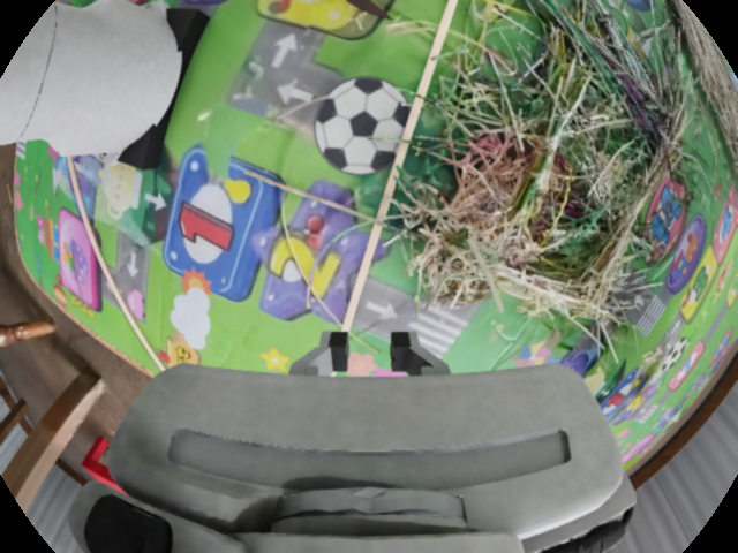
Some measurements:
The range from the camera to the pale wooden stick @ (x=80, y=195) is 0.239 metres.
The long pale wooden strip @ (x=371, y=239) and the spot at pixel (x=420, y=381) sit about 0.180 metres from each other.
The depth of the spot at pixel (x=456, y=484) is 0.069 metres.
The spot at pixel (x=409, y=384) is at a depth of 0.108 metres.
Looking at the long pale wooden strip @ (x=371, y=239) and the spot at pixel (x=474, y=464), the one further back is the long pale wooden strip @ (x=371, y=239).
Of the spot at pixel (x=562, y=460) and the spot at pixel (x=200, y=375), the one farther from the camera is the spot at pixel (x=200, y=375).
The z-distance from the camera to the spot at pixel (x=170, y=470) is 0.061 metres.
